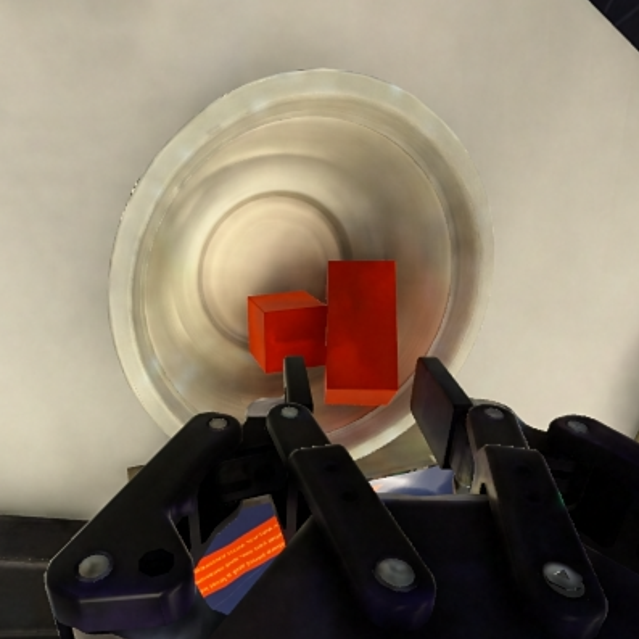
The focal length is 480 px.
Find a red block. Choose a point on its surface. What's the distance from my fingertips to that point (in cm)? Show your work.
Where the fingertips would meet: at (358, 378), depth ≈ 17.1 cm
Red block: at (369, 296), depth ≈ 20.7 cm
Ahead = object depth − fingertip depth = 20.7 − 17.1 = 3.6 cm
Right of the fingertips ≈ 1.2 cm
Down from the fingertips ≈ -3.5 cm
Distance = √(ahead² + right² + down²) = √(3.6² + 1.2² + (-3.5)²) = 5.2 cm
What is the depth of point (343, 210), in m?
0.225
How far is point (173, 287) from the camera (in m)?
0.213
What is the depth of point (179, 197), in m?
0.189
